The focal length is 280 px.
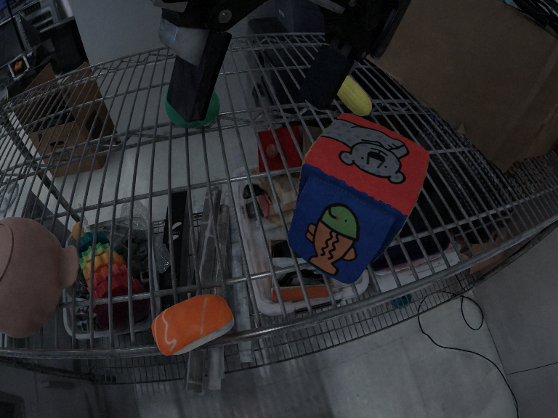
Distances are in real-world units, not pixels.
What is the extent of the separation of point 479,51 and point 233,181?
1.219ft

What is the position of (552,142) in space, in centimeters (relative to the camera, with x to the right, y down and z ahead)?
(49.6, -12.1, 31.8)

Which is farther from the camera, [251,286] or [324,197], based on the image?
[251,286]

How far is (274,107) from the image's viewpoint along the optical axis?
347 mm

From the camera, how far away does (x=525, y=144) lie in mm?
254

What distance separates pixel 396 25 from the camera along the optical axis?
13.5 cm

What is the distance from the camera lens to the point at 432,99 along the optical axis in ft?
1.144

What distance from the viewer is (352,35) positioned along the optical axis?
12.6 cm

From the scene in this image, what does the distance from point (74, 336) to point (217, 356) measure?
0.549 meters

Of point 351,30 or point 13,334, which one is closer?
point 351,30

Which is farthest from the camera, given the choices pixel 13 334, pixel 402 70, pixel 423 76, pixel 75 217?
pixel 75 217

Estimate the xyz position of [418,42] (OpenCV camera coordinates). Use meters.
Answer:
(0.224, -0.269, 0.352)

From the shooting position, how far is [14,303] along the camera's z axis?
14.0cm

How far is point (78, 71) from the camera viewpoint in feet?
1.387

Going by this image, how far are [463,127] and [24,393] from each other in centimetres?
99.1

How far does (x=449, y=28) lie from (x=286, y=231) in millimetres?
387

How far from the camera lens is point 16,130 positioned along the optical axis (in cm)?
33.0
